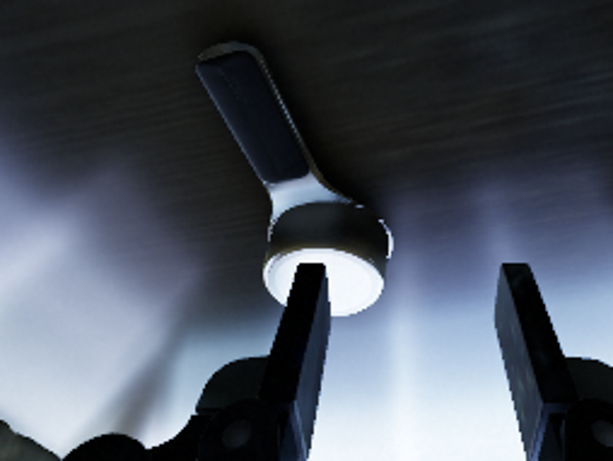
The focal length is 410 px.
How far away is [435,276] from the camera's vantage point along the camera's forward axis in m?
0.213

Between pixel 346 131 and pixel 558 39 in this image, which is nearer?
pixel 558 39

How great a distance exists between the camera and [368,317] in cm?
24.7

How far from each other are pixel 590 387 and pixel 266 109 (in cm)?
12.6

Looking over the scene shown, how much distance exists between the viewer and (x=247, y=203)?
20.0 cm

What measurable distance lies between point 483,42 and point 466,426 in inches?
11.98

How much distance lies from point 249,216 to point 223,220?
14mm

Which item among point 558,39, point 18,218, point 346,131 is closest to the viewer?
point 558,39

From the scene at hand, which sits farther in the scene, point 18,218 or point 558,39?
point 18,218

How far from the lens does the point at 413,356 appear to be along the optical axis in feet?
0.884

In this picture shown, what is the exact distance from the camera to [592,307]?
0.210 meters

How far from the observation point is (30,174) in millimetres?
211

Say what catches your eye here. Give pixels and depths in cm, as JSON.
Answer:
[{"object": "silver measuring cup", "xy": [247, 114], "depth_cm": 15.3}]

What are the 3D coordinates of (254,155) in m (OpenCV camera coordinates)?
(-0.017, -0.031, 0.166)

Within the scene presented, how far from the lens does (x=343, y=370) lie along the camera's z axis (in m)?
0.293

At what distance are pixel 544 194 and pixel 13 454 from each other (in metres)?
0.439

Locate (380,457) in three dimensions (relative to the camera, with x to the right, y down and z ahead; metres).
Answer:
(0.074, 0.190, 0.388)

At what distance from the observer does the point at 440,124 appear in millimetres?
150
